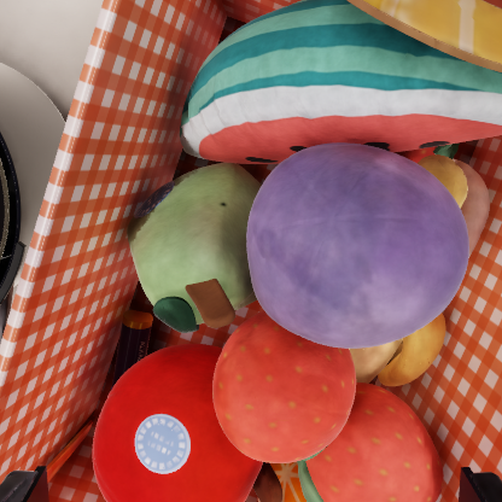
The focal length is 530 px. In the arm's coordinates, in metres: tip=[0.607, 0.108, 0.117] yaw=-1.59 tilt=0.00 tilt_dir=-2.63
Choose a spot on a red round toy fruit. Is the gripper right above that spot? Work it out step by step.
Red round toy fruit: pixel (262, 387)
Going straight down, the gripper lands at: (249, 357)
Gap right in the image ~ 0.004 m
Gap up in the image ~ -0.005 m
Image right, in the arm's axes = (cos(yaw), sin(yaw)) = (cos(-1.59), sin(-1.59)) = (-0.019, -1.000)
Image up, in the arm's axes = (-sin(yaw), cos(yaw)) = (1.000, -0.019)
Move = gap right * image right + gap up * image up = 0.004 * (-0.019, -1.000) + (-0.005) * (1.000, -0.019) = (-0.005, -0.004) m
New position = tip + move = (0.607, 0.108) + (-0.005, -0.004) = (0.602, 0.104) m
Distance to move = sqrt((-0.005)**2 + (-0.004)**2) = 0.006 m
Lined up (within 0.02 m)? 0.006 < 0.02, so yes
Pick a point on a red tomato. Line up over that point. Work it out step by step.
Red tomato: pixel (193, 463)
Going straight down, the gripper lands at: (249, 357)
Gap right in the image ~ -0.020 m
Gap up in the image ~ -0.045 m
Image right, in the arm's axes = (cos(yaw), sin(yaw)) = (cos(-1.59), sin(-1.59)) = (-0.019, -1.000)
Image up, in the arm's axes = (-sin(yaw), cos(yaw)) = (1.000, -0.019)
Move = gap right * image right + gap up * image up = -0.020 * (-0.019, -1.000) + (-0.045) * (1.000, -0.019) = (-0.045, 0.021) m
New position = tip + move = (0.607, 0.108) + (-0.045, 0.021) = (0.562, 0.129) m
Distance to move = sqrt((-0.045)**2 + 0.021**2) = 0.050 m
Lined up before the move (within 0.02 m)? 0.050 >= 0.02, so no
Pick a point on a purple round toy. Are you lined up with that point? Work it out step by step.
Purple round toy: pixel (322, 281)
Going straight down, the gripper lands at: (249, 357)
Gap right in the image ~ 0.019 m
Gap up in the image ~ 0.036 m
Image right, in the arm's axes = (cos(yaw), sin(yaw)) = (cos(-1.59), sin(-1.59)) = (-0.019, -1.000)
Image up, in the arm's axes = (-sin(yaw), cos(yaw)) = (1.000, -0.019)
Move = gap right * image right + gap up * image up = 0.019 * (-0.019, -1.000) + 0.036 * (1.000, -0.019) = (0.036, -0.020) m
New position = tip + move = (0.607, 0.108) + (0.036, -0.020) = (0.643, 0.088) m
Distance to move = sqrt(0.036**2 + (-0.020)**2) = 0.041 m
Lined up (within 0.02 m)? 0.041 >= 0.02, so no
